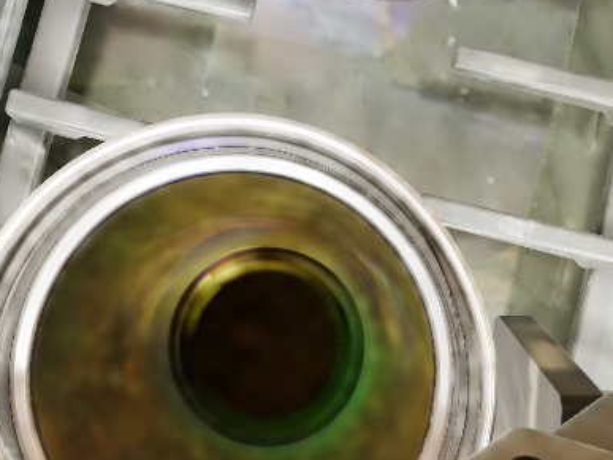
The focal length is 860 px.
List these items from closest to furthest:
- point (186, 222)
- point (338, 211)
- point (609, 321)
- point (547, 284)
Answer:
point (338, 211)
point (186, 222)
point (609, 321)
point (547, 284)

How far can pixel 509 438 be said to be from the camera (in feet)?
0.268

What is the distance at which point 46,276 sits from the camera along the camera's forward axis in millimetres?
135

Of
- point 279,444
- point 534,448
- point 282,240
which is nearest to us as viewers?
point 534,448

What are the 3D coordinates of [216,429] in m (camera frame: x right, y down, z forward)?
(-0.031, 0.068, 0.291)

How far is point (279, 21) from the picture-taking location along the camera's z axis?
397mm

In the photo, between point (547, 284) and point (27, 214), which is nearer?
point (27, 214)

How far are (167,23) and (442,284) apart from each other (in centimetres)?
30.3

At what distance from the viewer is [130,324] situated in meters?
0.221

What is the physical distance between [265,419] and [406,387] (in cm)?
12.6

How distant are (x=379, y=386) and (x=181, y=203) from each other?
85 millimetres

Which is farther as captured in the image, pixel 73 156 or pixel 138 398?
pixel 73 156

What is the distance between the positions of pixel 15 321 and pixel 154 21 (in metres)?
0.287

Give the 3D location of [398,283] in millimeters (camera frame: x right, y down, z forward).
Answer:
(18, 10, 167)

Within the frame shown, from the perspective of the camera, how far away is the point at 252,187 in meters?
0.168

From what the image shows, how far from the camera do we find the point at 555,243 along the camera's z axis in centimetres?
31.3

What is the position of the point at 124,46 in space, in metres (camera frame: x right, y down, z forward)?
(-0.083, -0.084, 0.395)

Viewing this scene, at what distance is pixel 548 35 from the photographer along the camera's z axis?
1.302 feet

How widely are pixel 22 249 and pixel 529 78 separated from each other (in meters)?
0.241

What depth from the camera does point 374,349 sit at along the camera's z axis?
0.253 metres

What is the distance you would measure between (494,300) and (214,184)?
9.80 inches

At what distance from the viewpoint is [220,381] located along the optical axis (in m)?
0.295

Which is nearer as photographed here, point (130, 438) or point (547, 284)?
point (130, 438)
